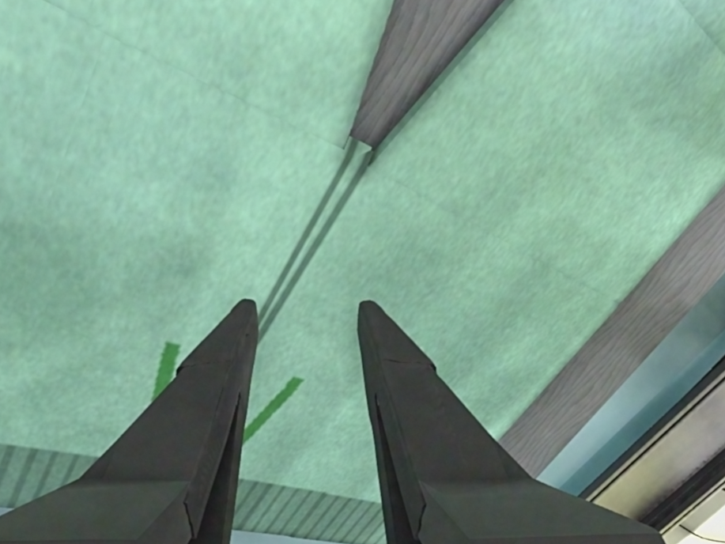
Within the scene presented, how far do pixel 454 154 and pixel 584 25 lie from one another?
0.167ft

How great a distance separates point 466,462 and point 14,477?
0.539 feet

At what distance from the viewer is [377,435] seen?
11.7 centimetres

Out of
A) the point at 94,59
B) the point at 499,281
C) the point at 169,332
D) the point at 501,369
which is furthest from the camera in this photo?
the point at 501,369

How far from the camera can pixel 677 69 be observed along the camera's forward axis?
6.95 inches

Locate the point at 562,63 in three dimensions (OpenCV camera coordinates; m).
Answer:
(0.060, -0.063, 0.161)

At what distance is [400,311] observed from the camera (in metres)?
0.189

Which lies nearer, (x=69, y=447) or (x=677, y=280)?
(x=69, y=447)

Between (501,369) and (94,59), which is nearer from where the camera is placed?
(94,59)

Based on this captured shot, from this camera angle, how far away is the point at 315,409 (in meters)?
0.200

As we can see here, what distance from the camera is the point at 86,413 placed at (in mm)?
164

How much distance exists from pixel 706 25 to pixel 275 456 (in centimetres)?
21.2

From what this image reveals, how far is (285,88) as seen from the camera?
0.135m

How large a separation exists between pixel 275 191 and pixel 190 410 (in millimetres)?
74

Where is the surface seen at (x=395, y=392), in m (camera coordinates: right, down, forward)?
(0.006, 0.024, 0.102)

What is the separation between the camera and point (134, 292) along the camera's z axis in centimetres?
14.9

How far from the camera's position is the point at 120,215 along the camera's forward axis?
13.6cm

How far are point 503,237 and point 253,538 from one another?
0.302m

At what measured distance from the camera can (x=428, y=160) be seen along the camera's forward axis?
0.528ft

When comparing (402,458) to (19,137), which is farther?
(19,137)

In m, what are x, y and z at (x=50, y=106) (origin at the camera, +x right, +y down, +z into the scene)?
(-0.075, -0.040, 0.117)

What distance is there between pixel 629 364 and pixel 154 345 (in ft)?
0.731

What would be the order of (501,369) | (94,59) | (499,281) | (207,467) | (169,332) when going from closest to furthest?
(207,467)
(94,59)
(169,332)
(499,281)
(501,369)
